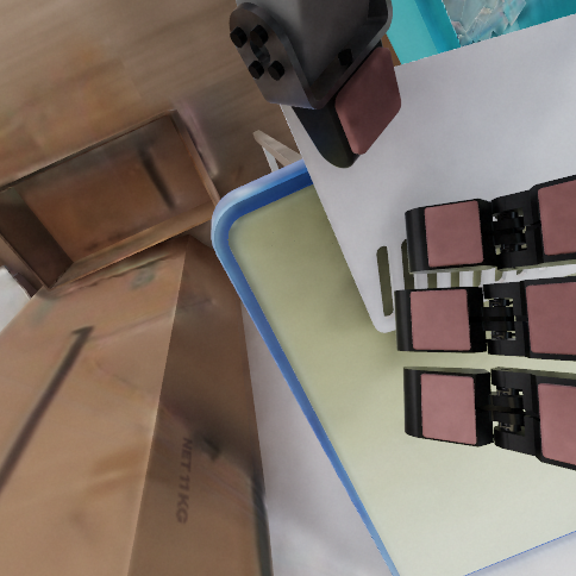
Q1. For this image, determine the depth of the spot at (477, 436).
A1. Looks like 0.13 m.

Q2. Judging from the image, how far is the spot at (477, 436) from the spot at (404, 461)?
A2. Straight line: 0.14 m.

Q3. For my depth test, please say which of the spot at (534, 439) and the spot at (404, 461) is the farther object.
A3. The spot at (404, 461), I'd say.

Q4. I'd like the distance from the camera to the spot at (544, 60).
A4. It's about 0.13 m away.

